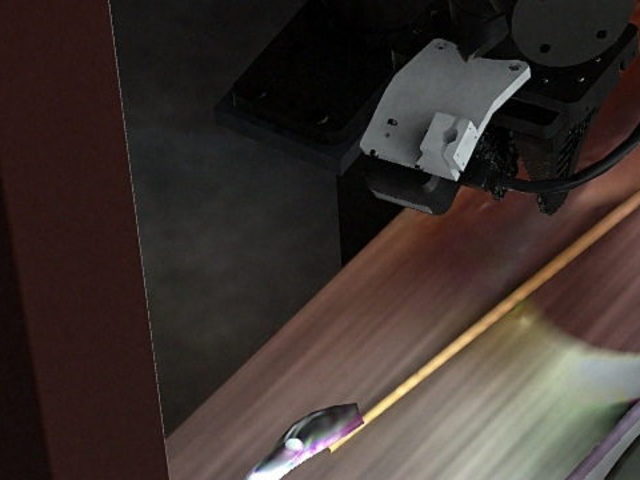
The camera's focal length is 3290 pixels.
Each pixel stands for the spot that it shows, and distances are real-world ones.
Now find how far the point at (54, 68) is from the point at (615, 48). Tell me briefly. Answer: 1.9 ft
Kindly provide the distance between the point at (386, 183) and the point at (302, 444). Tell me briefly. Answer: Roughly 0.4 ft.
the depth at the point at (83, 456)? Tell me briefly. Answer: Roughly 3.6 ft.
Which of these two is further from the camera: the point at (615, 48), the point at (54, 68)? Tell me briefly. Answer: The point at (615, 48) is farther.
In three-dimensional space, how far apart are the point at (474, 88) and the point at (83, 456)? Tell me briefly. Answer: About 1.5 ft apart.
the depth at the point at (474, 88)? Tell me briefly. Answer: It's 4.9 ft away.
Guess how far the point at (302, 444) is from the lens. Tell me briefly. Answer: The camera is 4.9 ft from the point at (302, 444).
